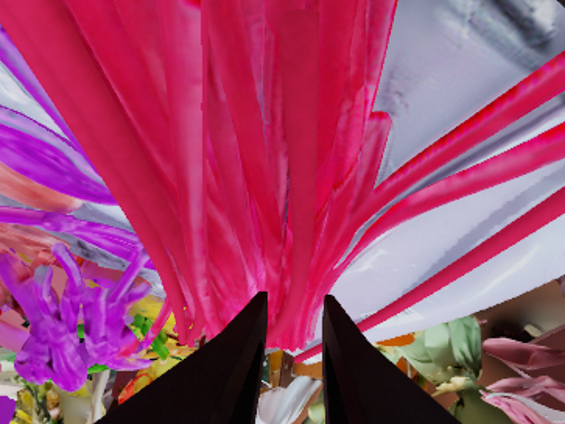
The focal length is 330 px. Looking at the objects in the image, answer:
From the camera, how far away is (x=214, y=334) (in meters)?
0.196

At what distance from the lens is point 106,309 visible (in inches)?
8.77

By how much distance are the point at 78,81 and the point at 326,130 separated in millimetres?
55

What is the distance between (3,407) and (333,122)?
300 millimetres

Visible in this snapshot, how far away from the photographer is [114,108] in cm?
7.0

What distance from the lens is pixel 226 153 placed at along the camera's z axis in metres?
0.090

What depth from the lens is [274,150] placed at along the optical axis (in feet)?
0.284

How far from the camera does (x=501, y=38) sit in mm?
73

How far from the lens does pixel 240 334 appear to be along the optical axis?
0.079m

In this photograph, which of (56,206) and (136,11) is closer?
(136,11)

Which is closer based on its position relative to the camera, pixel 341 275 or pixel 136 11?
pixel 136 11

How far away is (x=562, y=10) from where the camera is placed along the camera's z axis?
0.218 ft

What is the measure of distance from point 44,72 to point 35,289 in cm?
16.7

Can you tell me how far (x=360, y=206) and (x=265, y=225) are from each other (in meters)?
0.038

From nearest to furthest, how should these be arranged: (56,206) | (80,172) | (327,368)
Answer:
1. (327,368)
2. (80,172)
3. (56,206)

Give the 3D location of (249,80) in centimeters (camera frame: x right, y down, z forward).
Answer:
(-0.7, -2.8, 7.0)

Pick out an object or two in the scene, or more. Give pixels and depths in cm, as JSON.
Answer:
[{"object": "loose purple petal", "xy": [66, 162], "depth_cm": 14.3}, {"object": "crimson rod", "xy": [100, 109], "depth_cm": 6.7}]

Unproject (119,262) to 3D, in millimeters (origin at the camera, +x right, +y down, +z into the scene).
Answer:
(-116, 36, 243)
